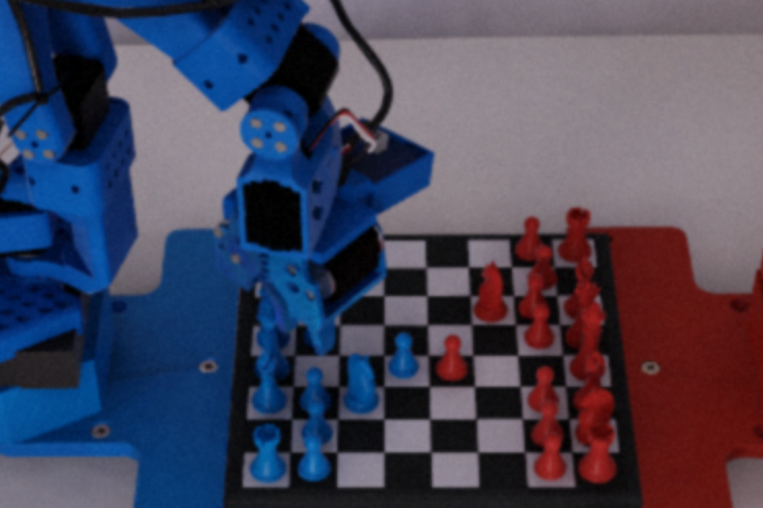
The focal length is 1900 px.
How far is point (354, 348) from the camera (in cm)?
92.9
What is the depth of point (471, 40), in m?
1.138
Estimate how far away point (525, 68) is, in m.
1.115
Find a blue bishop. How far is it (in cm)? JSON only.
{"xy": [272, 404], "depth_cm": 89.7}
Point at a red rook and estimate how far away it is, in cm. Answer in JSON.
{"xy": [601, 459], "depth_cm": 85.6}
